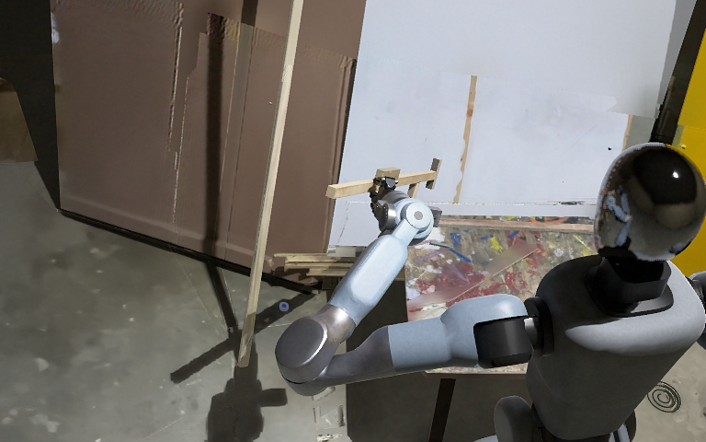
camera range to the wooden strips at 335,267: 2.43 m
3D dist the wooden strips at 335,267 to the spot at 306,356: 1.21 m
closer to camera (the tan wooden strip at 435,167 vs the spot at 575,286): the spot at 575,286
